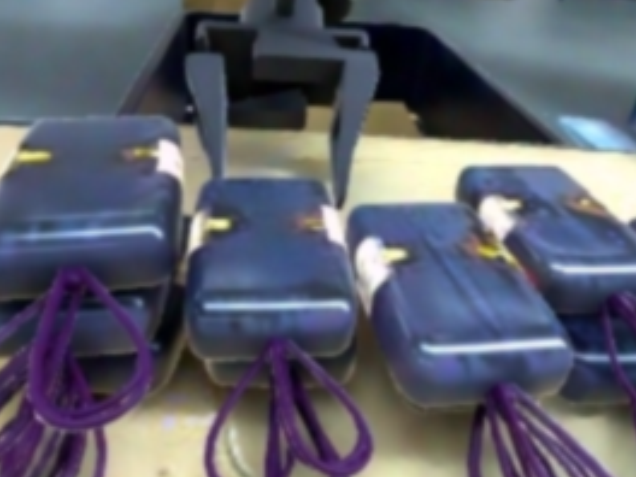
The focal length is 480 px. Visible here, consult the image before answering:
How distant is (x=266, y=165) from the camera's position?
1.044 feet

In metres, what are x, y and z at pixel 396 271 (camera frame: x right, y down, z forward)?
(0.028, 0.010, 0.173)

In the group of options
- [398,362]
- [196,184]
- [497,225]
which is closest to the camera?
[398,362]

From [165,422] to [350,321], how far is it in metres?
0.076

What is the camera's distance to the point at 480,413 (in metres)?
0.175

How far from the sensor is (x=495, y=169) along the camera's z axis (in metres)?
0.238

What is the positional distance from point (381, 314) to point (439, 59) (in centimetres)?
75.5

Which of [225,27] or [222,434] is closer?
[222,434]

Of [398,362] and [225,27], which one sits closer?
[398,362]

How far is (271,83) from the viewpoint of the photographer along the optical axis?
0.984 feet

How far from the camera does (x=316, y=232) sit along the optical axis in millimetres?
185

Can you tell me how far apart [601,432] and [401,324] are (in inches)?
3.82

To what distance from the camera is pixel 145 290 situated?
0.156 m

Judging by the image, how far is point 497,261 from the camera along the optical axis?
0.183 m

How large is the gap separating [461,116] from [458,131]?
23 millimetres

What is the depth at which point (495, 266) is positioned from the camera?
0.592ft

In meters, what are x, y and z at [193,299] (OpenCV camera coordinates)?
(-0.039, 0.018, 0.155)

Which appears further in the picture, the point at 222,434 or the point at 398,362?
the point at 222,434

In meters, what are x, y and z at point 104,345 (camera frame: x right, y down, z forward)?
(-0.066, 0.032, 0.155)

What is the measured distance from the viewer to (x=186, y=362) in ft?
0.645

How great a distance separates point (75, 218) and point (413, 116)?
82.3cm

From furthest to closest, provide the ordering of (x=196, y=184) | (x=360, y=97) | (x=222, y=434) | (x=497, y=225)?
(x=196, y=184)
(x=360, y=97)
(x=497, y=225)
(x=222, y=434)

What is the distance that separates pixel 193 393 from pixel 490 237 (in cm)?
12.8
